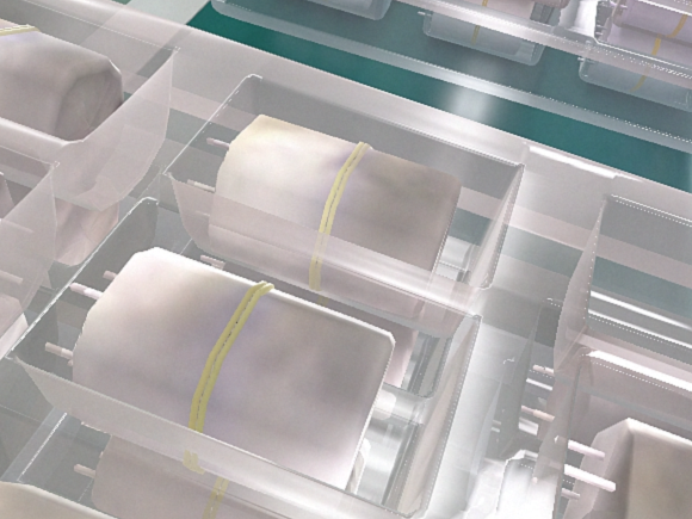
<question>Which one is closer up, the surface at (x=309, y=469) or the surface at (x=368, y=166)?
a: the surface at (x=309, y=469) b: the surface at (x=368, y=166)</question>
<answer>a</answer>
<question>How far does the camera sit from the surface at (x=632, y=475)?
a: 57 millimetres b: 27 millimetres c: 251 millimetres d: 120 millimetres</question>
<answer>d</answer>
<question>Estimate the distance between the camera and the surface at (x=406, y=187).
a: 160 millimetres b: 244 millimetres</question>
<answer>a</answer>
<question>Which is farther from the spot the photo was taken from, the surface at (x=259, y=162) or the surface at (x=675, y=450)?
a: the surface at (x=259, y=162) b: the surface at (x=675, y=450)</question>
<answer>a</answer>
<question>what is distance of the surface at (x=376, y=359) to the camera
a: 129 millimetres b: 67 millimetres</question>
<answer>a</answer>
